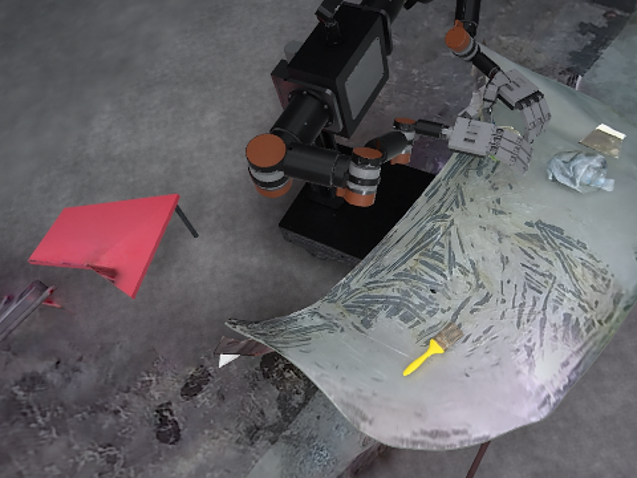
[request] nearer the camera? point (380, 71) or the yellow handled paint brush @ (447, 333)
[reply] yellow handled paint brush @ (447, 333)
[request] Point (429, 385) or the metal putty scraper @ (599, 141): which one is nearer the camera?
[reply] point (429, 385)
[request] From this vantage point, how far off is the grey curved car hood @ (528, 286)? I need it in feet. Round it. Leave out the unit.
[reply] 6
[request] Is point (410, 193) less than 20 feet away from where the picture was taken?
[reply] Yep
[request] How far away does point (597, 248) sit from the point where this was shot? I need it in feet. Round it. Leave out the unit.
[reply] 6
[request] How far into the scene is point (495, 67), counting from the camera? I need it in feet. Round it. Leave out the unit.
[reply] 7
